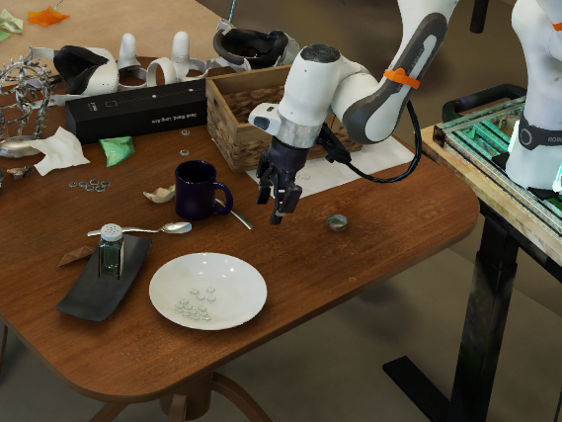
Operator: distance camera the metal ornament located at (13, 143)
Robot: around 2.84 metres
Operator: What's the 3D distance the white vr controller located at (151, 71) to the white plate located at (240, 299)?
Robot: around 0.77 metres
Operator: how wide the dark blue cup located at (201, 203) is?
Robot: around 0.11 metres
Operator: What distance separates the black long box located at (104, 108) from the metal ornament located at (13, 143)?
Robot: around 0.21 metres
